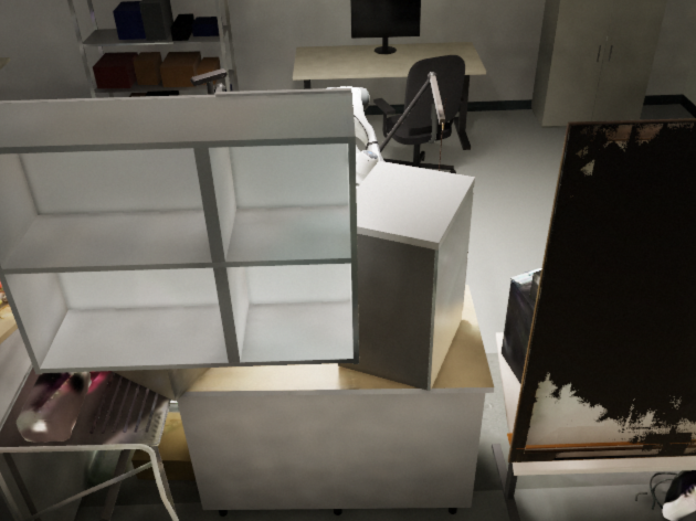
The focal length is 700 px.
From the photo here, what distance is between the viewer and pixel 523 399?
7.292ft

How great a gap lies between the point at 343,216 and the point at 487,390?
1017mm

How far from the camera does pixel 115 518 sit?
3236 mm

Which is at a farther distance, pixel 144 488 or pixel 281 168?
pixel 144 488

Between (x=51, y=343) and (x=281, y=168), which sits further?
(x=51, y=343)

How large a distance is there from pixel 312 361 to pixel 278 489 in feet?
3.902

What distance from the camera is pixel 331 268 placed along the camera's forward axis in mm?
2254

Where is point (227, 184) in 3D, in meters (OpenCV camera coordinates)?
(-0.339, -0.212, 1.952)

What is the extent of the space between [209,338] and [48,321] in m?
0.499

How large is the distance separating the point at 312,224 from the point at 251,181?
8.87 inches

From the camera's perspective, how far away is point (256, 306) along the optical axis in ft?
7.603

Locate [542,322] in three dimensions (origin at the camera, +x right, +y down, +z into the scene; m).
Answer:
(0.570, 0.183, 2.039)

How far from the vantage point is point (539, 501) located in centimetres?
325.2

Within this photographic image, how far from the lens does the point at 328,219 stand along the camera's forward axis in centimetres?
205.6

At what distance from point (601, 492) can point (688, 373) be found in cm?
133.6

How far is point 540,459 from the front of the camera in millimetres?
2400

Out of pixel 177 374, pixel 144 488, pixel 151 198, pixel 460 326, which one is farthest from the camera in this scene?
pixel 144 488

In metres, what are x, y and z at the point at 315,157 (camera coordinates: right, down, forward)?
(-0.095, -0.300, 2.024)

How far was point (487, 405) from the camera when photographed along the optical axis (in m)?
3.744

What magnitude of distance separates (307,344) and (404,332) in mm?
492

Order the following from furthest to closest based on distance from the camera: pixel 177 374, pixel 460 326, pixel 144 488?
pixel 144 488
pixel 460 326
pixel 177 374

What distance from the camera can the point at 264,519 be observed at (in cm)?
321.2

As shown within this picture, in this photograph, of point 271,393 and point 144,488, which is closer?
point 271,393
